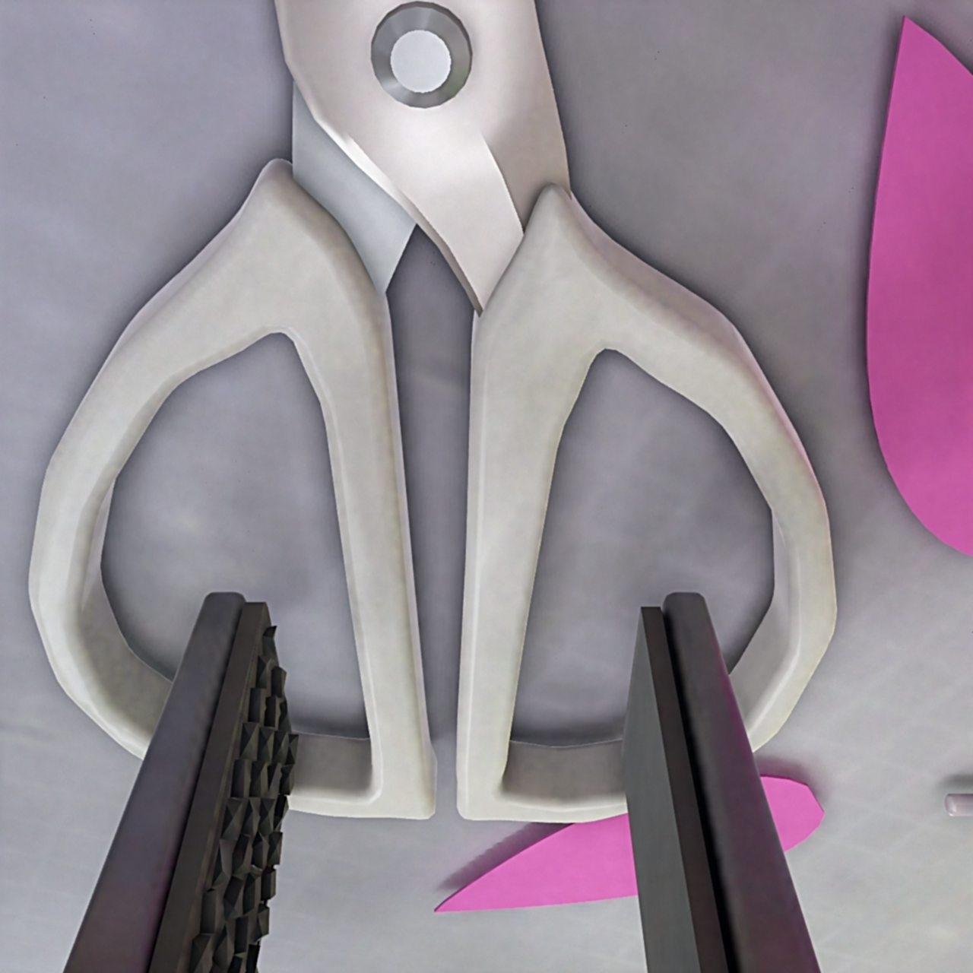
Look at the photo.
Does the TCP fall short of the spot at pixel (448,635) after 4 centimetres along its heading? (yes/no) Answer: No
Estimate how far the white scissors sits to the left or right of the gripper tips. Answer in cm. Digits only. Positive means right. Answer: -0.3
Left/right offset of the spot at pixel (357,75) with respect to the end effector? Answer in cm. Digits only. Use signs: + is right. Answer: -0.7
So if I just push forward from here, do I pass within 4 centimetres of the spot at pixel (434,367)? (yes/no) Answer: Yes
